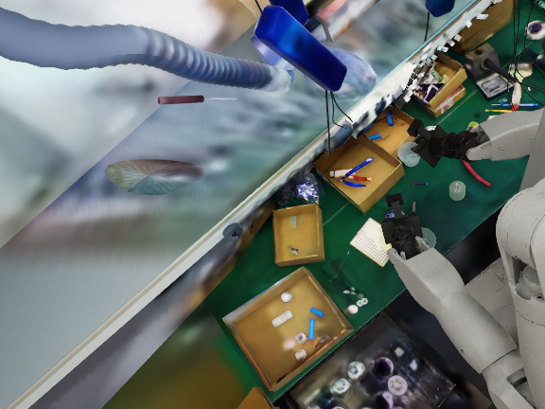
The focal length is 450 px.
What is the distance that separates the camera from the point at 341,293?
139.1 centimetres

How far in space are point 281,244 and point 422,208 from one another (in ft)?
1.542

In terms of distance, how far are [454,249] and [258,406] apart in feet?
4.135

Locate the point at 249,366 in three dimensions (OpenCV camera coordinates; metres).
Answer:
(-0.073, 0.510, 1.410)

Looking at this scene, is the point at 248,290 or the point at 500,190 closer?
the point at 500,190

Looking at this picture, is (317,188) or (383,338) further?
(383,338)

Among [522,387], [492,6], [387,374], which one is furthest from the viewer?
[387,374]

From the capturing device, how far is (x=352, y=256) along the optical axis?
56.16 inches

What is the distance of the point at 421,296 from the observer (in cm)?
104.8

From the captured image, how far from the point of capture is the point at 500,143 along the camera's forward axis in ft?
3.639

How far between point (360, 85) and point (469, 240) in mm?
1364

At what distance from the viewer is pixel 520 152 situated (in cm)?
112.2

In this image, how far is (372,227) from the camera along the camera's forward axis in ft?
4.709

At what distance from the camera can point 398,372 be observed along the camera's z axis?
164.8 centimetres

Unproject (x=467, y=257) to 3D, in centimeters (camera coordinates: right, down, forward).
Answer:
(89.7, 24.6, 207.1)

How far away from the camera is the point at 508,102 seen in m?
1.434

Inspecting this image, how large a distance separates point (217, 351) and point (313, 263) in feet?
1.403
